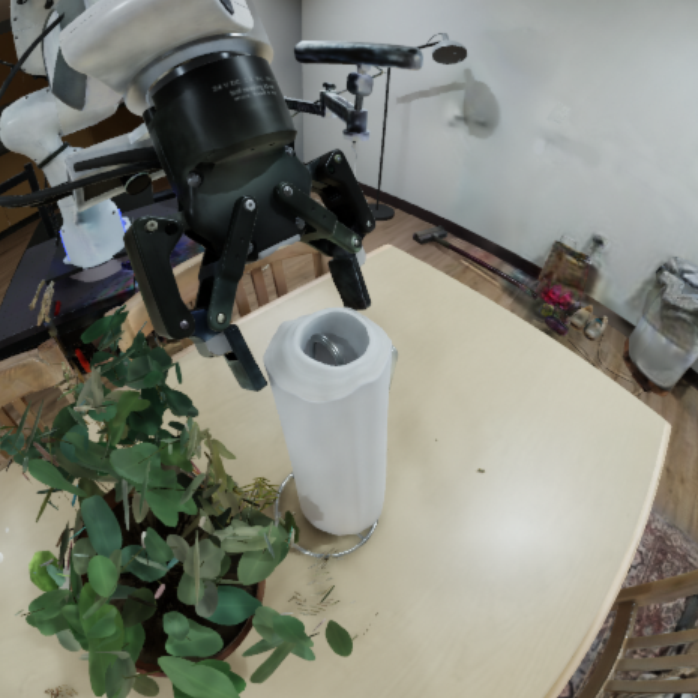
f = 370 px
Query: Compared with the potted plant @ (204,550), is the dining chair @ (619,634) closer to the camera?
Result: No
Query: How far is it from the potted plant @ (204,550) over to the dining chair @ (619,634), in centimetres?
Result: 78.8 cm
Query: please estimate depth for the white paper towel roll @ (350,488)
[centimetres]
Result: 27.8 cm
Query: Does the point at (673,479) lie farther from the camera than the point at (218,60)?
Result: Yes
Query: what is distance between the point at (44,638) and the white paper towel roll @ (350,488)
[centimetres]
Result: 44.8 cm
